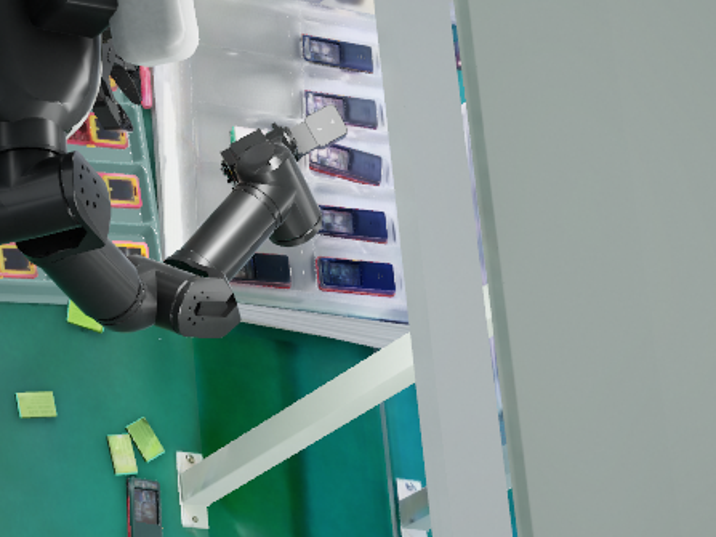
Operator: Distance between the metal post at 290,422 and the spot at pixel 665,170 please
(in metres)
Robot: 0.60 m
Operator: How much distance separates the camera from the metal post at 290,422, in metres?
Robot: 4.03 m
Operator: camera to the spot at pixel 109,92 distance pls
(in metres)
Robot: 4.21 m
